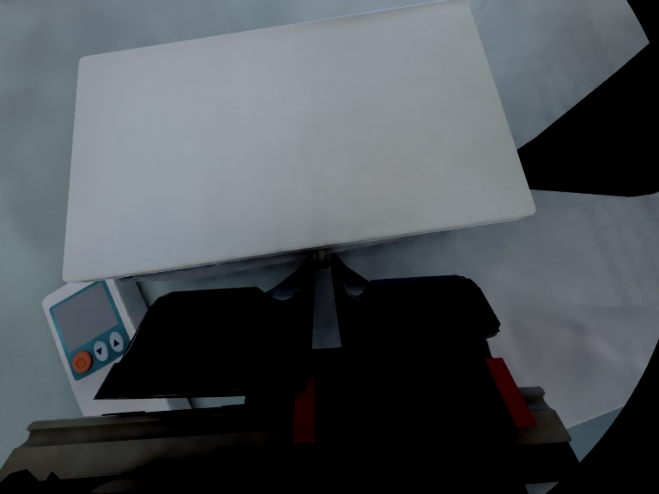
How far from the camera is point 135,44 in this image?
0.21 meters

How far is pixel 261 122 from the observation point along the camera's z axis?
0.11 meters

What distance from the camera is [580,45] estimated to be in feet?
0.65

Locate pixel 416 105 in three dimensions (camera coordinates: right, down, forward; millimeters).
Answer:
(49, -80, 110)

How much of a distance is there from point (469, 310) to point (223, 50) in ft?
0.60

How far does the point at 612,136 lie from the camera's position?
0.270 ft

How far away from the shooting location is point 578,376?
15.6cm

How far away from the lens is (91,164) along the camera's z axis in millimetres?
111

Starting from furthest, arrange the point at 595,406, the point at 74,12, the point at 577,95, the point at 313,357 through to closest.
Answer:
the point at 74,12 → the point at 577,95 → the point at 595,406 → the point at 313,357

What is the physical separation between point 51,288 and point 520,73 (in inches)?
19.26

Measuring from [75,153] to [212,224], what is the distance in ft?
0.31

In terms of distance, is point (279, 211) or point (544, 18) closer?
point (279, 211)

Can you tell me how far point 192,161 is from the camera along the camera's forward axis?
0.11m

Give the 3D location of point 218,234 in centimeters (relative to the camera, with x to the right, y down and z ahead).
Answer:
(-5.8, -0.6, 10.2)

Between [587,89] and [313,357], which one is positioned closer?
[313,357]

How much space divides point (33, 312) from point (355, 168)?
0.30m

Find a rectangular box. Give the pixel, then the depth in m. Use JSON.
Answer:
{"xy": [244, 141], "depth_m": 0.110}

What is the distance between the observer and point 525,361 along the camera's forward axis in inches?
6.22
